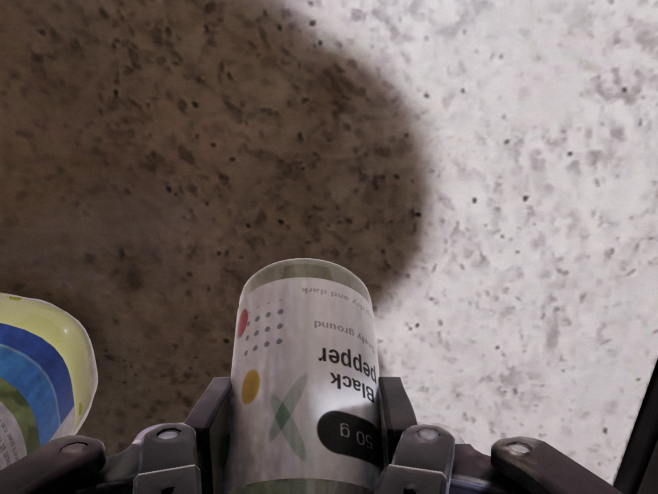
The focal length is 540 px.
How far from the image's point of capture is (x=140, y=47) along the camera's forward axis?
0.22 meters

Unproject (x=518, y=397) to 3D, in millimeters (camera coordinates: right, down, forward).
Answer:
(98, 77, 280)

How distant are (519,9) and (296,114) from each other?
99 millimetres

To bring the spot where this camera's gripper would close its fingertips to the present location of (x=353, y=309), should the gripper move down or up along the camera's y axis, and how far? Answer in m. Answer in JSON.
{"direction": "up", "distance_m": 0.031}

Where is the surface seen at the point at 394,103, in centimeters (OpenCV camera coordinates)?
(2.8, -6.1, 22.9)

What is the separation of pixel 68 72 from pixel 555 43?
0.660 ft

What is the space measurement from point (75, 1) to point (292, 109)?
0.10m

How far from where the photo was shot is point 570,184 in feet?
0.79

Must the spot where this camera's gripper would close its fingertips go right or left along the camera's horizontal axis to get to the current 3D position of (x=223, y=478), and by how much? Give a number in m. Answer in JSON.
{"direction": "left", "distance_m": 0.020}

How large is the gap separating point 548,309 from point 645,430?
0.09 m

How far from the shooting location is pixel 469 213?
245 millimetres

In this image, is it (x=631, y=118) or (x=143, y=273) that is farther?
(x=143, y=273)

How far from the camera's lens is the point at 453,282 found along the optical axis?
0.26 meters

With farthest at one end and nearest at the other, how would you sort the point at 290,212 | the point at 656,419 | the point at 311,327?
the point at 656,419 > the point at 290,212 > the point at 311,327

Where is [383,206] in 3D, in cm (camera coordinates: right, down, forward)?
(2.5, -1.8, 24.5)

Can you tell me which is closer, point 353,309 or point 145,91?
point 353,309

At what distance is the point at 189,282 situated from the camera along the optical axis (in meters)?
0.26

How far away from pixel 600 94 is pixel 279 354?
17.5 cm

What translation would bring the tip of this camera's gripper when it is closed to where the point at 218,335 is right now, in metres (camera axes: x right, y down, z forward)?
(-0.048, -0.006, 0.101)

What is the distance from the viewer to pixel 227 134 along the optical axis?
23.5 cm

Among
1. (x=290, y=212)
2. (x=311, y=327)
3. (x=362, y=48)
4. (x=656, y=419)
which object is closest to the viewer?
(x=311, y=327)

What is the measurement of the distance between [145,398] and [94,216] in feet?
0.33

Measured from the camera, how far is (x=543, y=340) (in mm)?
268

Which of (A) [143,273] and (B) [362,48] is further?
(A) [143,273]

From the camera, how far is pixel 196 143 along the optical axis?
9.30 inches

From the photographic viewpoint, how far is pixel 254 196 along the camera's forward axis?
0.801ft

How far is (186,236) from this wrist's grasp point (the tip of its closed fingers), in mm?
116
